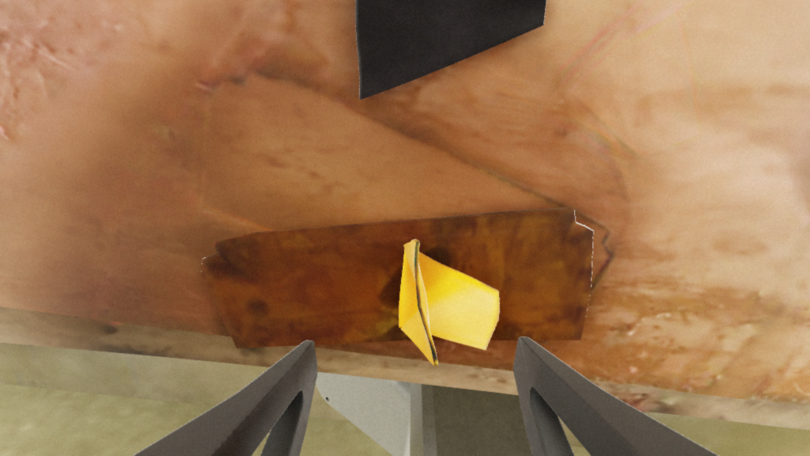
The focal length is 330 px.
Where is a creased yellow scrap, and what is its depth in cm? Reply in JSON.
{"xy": [424, 279], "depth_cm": 14.0}
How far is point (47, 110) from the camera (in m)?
0.12
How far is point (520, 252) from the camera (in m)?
0.14
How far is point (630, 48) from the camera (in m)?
0.11
